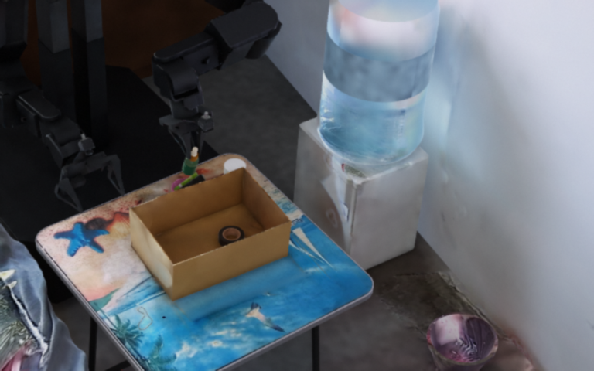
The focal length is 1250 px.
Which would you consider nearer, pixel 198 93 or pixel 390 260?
pixel 198 93

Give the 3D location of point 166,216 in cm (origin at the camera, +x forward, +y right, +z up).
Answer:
(280.3, -29.2, -6.8)

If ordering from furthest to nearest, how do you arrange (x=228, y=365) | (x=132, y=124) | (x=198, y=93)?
(x=132, y=124) > (x=198, y=93) > (x=228, y=365)

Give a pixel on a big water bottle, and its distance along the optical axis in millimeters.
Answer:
[385,75], 3027 millimeters

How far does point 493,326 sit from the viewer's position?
3291mm

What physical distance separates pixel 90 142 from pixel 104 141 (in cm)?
70.1

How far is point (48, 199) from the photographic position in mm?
3201

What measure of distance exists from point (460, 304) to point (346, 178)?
475 mm

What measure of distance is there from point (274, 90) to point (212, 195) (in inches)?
48.48

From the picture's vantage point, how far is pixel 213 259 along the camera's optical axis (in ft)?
8.715

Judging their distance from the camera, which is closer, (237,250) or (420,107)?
(237,250)

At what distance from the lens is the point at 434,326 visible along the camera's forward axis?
317.4cm

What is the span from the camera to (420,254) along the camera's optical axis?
3483 mm

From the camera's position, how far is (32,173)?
10.745ft

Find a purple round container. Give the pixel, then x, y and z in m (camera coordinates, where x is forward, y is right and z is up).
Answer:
(448, 347), at (3.216, 0.391, -0.417)

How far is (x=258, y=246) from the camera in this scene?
106.90 inches

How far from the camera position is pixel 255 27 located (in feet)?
9.226

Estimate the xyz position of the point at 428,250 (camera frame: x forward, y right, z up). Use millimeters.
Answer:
(3500, 369, -181)

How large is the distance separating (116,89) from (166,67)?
3.002ft

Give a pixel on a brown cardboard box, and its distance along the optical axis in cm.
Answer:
[196,212], 284.9 cm
